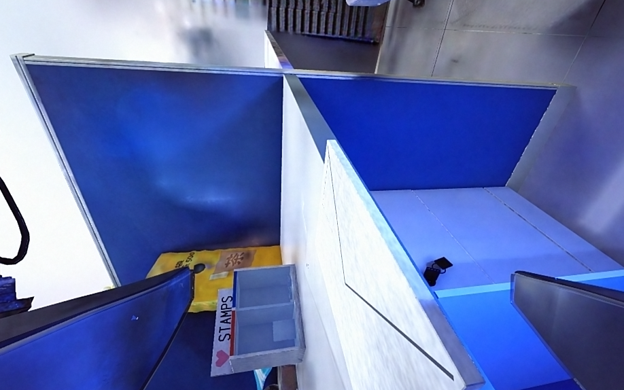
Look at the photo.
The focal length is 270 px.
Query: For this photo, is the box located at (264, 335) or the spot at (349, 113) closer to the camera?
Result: the box located at (264, 335)
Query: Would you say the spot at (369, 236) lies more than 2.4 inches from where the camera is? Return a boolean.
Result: true
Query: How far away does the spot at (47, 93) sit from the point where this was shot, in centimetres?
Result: about 48.0 centimetres
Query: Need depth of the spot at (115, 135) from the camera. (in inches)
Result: about 21.2 inches
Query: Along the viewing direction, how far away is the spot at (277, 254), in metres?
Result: about 0.744 metres
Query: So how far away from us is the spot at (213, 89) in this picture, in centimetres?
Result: about 52.3 centimetres
